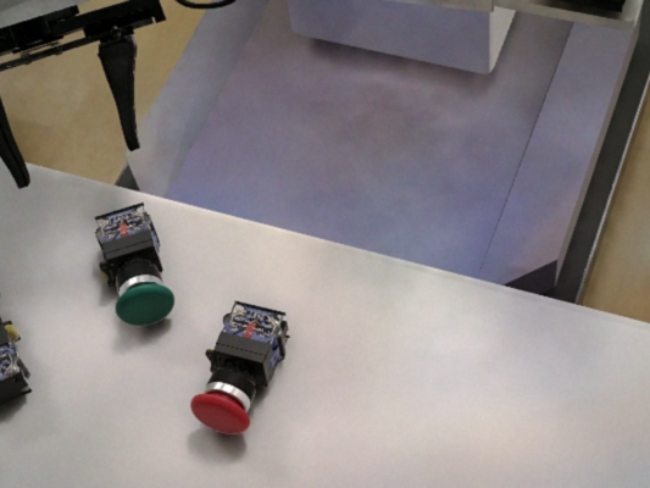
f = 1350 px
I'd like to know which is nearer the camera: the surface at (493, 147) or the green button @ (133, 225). green button @ (133, 225)
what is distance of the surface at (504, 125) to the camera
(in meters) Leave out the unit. 1.60
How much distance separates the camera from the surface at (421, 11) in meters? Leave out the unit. 1.56
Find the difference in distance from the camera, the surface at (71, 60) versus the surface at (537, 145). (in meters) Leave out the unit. 0.40
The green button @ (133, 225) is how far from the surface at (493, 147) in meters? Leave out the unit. 0.78
